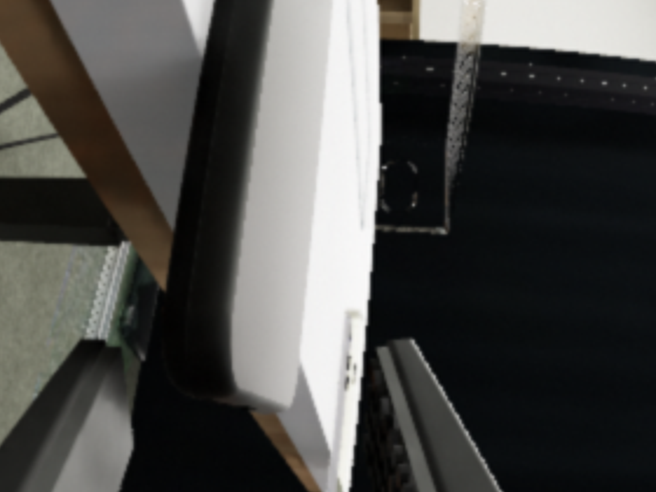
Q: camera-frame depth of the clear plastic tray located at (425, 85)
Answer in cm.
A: 38.9
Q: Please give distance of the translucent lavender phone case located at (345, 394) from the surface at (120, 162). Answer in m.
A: 0.302
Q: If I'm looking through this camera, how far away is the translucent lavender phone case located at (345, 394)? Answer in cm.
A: 42.0
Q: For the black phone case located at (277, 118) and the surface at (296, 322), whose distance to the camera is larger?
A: surface at (296, 322)
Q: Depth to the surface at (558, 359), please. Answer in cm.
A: 170.7
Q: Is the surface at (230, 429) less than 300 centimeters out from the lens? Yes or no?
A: yes
